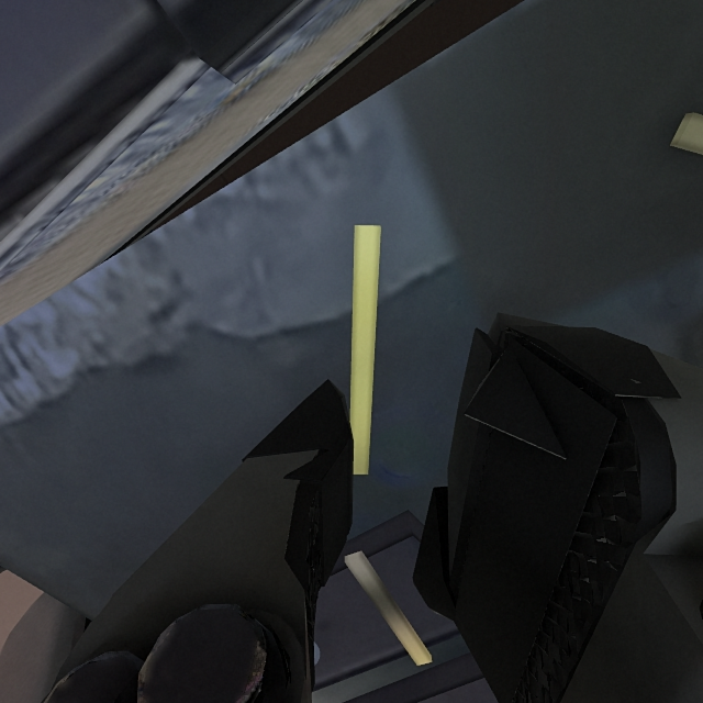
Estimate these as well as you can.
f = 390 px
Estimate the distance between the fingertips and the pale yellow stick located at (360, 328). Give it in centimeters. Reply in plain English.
Estimated at 2.2 cm.
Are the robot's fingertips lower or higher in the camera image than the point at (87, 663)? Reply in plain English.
The robot's fingertips are higher in the camera image.
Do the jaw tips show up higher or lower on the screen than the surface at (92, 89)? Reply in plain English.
In the photo, the jaw tips appear lower than the surface at (92, 89).
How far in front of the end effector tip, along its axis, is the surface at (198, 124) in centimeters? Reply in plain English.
About 5.5 cm, forward only.
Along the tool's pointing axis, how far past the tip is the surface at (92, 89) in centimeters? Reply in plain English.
Approx. 1.7 cm.
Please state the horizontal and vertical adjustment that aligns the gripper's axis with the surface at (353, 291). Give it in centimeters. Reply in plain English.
Move 0.7 cm left and 2.3 cm up to align with the surface at (353, 291).
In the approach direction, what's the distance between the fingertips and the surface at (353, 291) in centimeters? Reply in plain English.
It's 1.6 cm.
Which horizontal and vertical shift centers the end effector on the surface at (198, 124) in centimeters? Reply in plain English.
4.9 cm left and 5.9 cm up, roughly.
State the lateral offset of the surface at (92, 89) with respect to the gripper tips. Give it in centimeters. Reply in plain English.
For the surface at (92, 89): 5.5 cm left.
